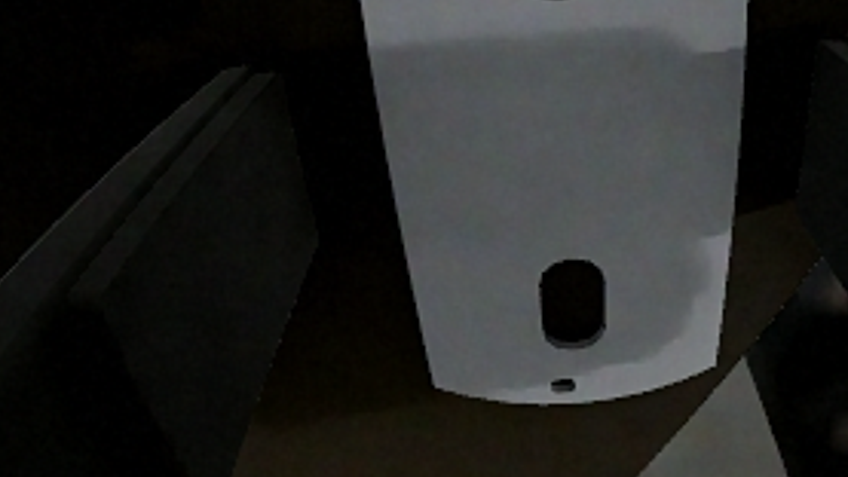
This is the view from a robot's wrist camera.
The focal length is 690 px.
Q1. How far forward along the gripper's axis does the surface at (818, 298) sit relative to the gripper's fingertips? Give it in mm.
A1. Roughly 266 millimeters.

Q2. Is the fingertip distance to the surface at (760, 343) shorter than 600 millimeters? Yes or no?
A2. Yes

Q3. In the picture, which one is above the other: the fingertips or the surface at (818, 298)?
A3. In the picture, the fingertips are above the surface at (818, 298).

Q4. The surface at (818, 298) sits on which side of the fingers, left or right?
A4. Right, no doubt.

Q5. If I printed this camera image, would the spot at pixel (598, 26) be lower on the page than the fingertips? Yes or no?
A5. No.

